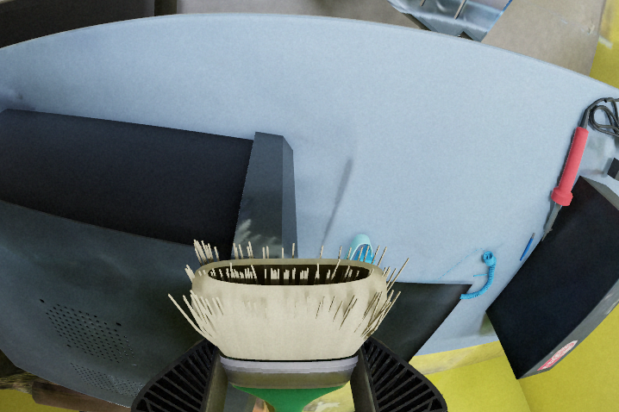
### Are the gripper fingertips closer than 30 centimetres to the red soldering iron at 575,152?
No.

